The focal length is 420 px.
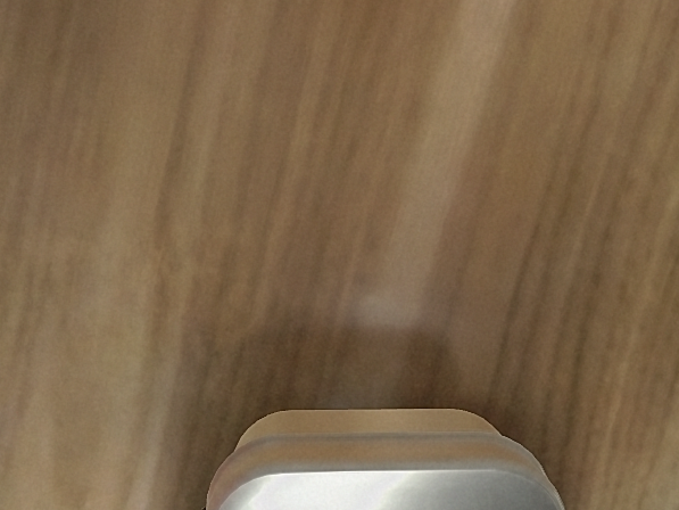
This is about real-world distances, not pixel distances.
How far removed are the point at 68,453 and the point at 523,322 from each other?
128 millimetres

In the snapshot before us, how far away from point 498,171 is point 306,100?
0.05 metres

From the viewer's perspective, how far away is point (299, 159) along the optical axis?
0.11 m

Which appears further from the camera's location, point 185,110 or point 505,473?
point 185,110

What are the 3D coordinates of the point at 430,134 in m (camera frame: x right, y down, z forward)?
(0.023, -0.030, 0.110)

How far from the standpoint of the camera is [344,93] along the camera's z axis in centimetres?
10.9

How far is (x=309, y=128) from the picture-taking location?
0.358 ft

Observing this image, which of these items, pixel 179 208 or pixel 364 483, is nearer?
pixel 364 483

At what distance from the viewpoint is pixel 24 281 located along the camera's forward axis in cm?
10.9

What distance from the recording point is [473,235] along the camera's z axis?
111 mm

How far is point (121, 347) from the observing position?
0.11 m

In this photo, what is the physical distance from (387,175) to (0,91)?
100 mm

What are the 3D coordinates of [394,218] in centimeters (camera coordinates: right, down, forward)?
(1.4, -0.9, 11.0)

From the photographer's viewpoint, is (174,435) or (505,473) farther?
(174,435)

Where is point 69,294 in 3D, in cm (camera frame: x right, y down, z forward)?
(-7.2, 1.1, 10.9)

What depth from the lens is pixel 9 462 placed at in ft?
0.36

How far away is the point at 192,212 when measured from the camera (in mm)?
109

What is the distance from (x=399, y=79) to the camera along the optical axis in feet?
0.36

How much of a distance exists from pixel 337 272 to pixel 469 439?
5.3cm

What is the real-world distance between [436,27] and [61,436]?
0.476 ft

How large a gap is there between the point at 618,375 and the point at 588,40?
8.6 cm
